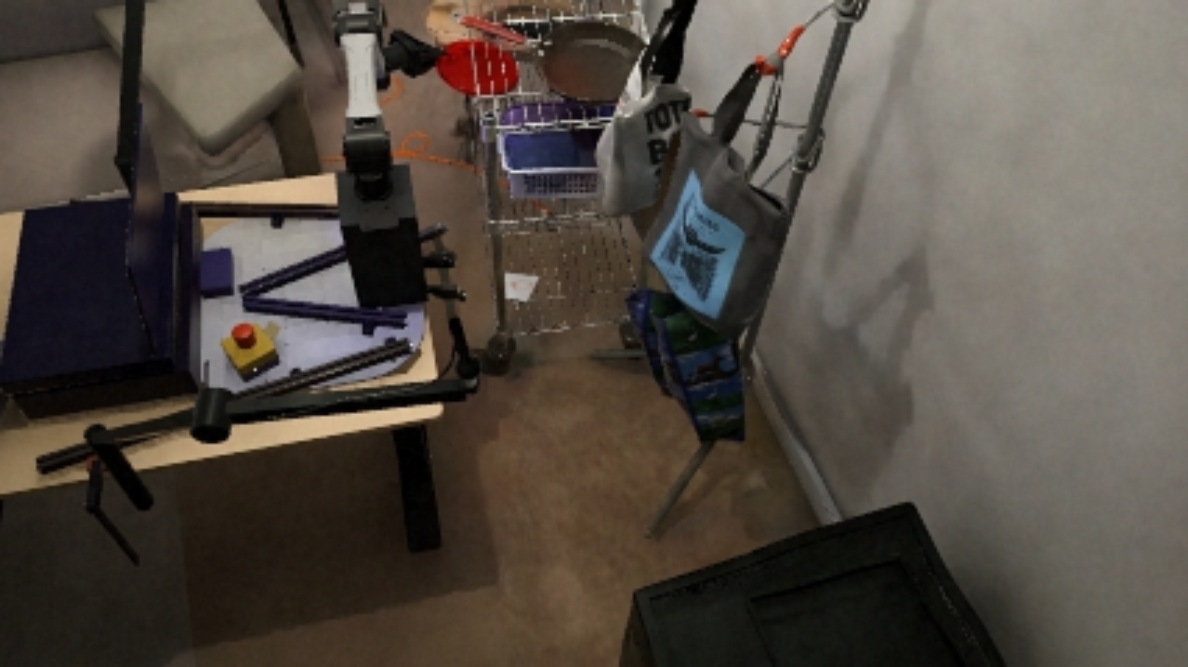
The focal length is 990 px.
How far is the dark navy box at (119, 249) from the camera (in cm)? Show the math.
Physical size: about 30.3 cm
Edges: (17, 249), (180, 249)
Size in the image = 180 - 17 = 163 px
Distance from the camera = focal length * physical size / size in the image = 990 * 30.3 / 163 = 184.0 cm
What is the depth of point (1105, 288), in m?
1.470
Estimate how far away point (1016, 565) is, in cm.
184.5
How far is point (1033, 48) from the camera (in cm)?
149.5
